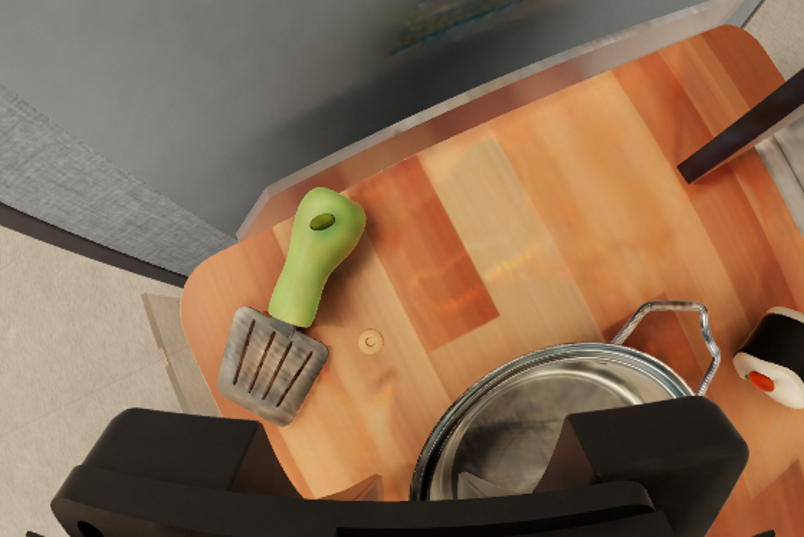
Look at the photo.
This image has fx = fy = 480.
Q: How far is the spot at pixel 256,356 from the tool's pointing line, up or down, in the wrist camera image?
1: down: 3.3 centimeters
2: up: 3.3 centimeters
A: 2
Q: in gripper-cam coordinates, is the spatula an up move or a down move?
1: down
2: up
A: 2
Q: How far must the jaws travel forward to reach the level of the spatula?
1: 2.7 centimeters
2: 0.4 centimeters
3: 0.7 centimeters
4: 1.4 centimeters
A: 1
Q: Let me know the depth of the spot at pixel 16,123.
1: 33.4 centimeters
2: 15.7 centimeters
3: 70.9 centimeters
A: 2
Q: Euclidean distance, fingertips → the spot at pixel 574,164?
1: 12.6 centimeters
2: 6.2 centimeters
3: 25.6 centimeters
4: 3.1 centimeters
A: 1
